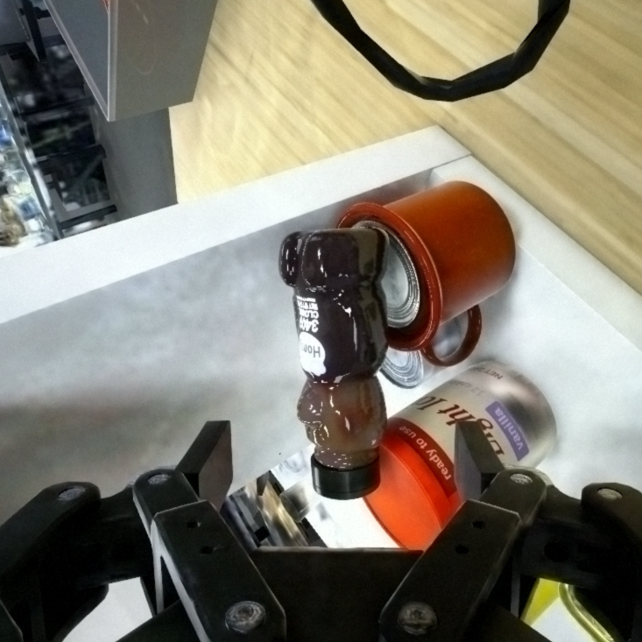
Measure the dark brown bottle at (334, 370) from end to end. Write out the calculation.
Physical size ≈ 13.1 cm
Edges: (334, 228), (334, 469)
Apparent size = 469 − 228 = 241 px
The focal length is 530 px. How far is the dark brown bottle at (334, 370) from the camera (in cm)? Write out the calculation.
Depth = focal length × physical size / apparent size = 530 × 13.1 / 241 = 28.8 cm
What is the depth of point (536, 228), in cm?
33.2
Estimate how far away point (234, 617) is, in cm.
7.7
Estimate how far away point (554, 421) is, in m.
0.351
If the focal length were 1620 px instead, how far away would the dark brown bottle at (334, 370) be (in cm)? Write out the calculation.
Depth = focal length × physical size / apparent size = 1620 × 13.1 / 241 = 88.1 cm
